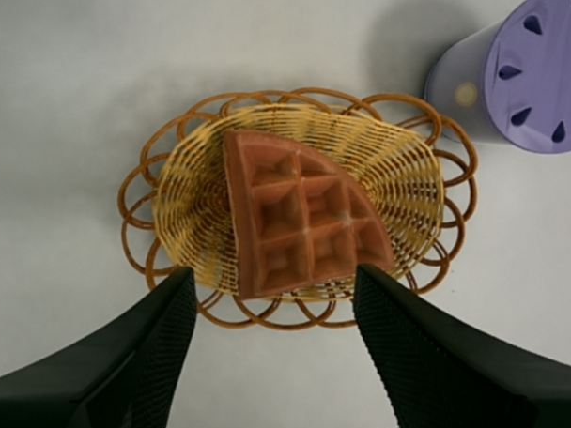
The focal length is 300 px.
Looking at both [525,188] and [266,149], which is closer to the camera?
[266,149]

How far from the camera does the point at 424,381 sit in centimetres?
7.7

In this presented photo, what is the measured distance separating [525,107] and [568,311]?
19.3 cm

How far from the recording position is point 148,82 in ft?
0.541

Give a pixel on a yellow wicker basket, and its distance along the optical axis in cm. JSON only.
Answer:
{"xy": [211, 162], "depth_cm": 16.9}

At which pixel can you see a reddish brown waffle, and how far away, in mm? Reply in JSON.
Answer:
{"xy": [290, 249], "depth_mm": 150}

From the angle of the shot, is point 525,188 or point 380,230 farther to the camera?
point 525,188

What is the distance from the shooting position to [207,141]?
0.149 metres

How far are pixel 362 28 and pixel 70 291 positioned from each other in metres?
0.245

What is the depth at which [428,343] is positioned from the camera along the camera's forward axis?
7.4 cm

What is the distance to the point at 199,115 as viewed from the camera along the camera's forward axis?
0.427 feet

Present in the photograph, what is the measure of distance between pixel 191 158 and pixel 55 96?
9.2cm

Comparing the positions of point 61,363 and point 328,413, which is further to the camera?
point 328,413

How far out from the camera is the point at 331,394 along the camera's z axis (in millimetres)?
241

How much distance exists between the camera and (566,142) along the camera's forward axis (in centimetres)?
15.7

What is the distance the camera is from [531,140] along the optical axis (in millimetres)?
154

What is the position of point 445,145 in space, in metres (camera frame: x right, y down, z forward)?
(0.102, -0.047, 0.208)

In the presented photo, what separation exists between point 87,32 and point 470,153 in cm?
21.3

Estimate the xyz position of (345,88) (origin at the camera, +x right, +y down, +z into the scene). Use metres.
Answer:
(0.034, -0.079, 0.187)
